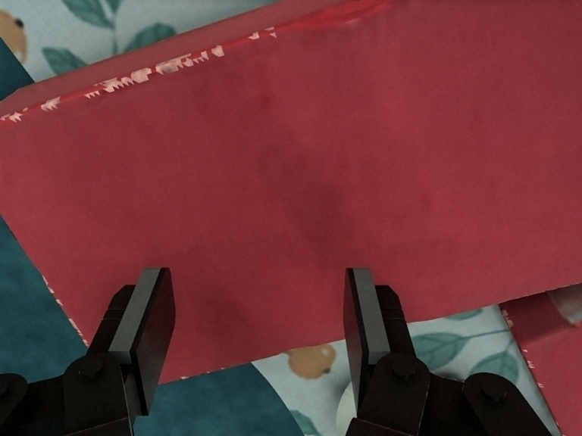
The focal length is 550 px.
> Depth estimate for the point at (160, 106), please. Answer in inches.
Roughly 6.2 inches
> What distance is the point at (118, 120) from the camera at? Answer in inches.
Roughly 6.3 inches
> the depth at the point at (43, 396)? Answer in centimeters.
Roughly 12.2 centimeters
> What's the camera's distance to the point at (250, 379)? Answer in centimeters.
Roughly 28.4 centimeters
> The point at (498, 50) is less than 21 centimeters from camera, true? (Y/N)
Y
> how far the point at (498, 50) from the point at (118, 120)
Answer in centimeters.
Roughly 10.8 centimeters
